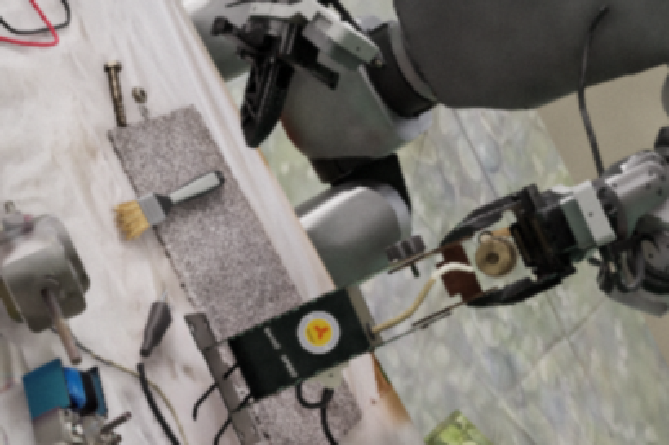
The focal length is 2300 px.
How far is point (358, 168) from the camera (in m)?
2.25
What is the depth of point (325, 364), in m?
1.74
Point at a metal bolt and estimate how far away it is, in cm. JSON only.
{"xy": [115, 66], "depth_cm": 191.2}
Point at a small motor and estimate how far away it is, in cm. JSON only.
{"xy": [61, 426], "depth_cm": 160.2}
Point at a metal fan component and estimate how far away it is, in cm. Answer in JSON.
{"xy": [49, 292], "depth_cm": 160.9}
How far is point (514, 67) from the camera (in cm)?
210.1
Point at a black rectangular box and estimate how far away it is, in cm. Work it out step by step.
Position in the image: (318, 333)
Edges: (215, 382), (471, 267)
Size in pixels = sqrt((471 - 215)**2 + (382 - 267)**2) = 281 px
Real size ~ 22.3 cm
Distance from the camera = focal length * real size / size in pixels = 2300 * 22.3 / 281 = 182.5 cm
